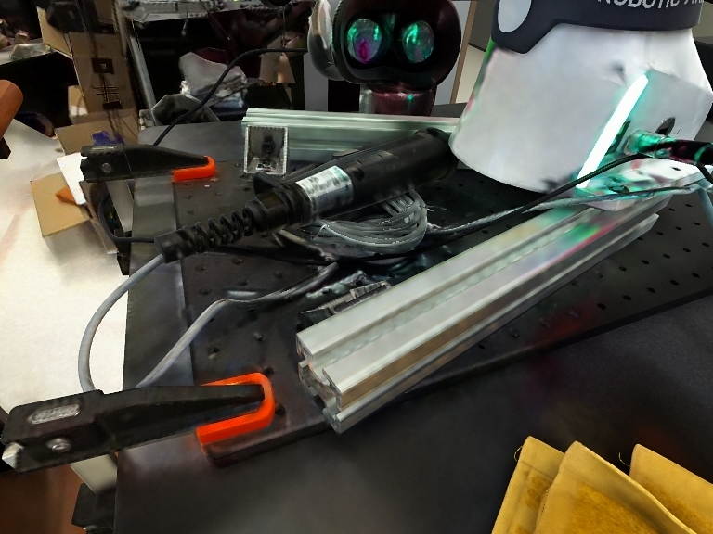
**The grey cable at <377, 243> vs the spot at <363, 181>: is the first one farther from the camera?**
no

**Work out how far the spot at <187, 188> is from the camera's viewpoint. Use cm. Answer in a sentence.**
The spot at <187, 188> has a depth from the camera of 36.1 cm.

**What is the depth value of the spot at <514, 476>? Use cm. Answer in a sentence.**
The spot at <514, 476> lies at roughly 19.1 cm from the camera.

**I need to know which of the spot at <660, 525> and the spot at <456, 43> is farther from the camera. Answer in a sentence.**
Looking at the spot at <660, 525> and the spot at <456, 43>, the one further back is the spot at <456, 43>.

